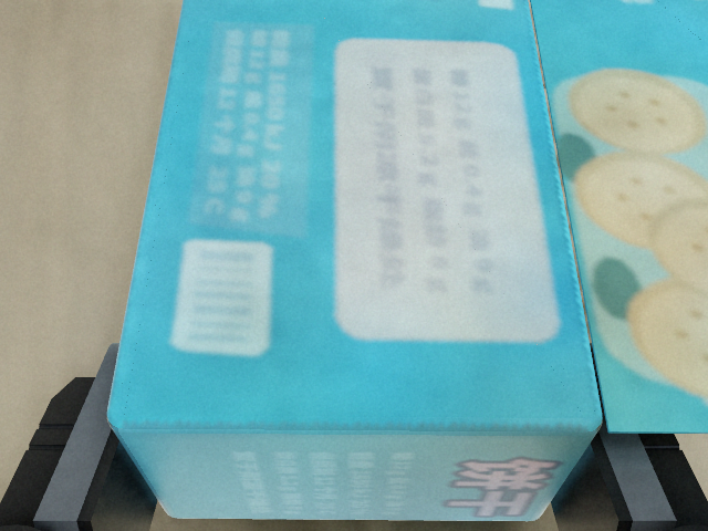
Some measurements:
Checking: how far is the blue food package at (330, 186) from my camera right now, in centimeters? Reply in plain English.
Close to 11.7 cm.
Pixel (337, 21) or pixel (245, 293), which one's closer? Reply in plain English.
Pretty sure it's pixel (245, 293).
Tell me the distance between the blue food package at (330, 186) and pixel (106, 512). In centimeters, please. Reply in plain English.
Approximately 5.2 cm.
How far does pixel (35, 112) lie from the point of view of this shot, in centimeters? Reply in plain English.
It's 21.2 cm away.
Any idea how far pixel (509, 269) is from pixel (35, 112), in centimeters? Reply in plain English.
Around 15.1 cm.
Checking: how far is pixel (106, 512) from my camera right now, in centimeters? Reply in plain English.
9.9 cm, roughly.
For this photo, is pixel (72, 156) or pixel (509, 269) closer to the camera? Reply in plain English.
Pretty sure it's pixel (509, 269).
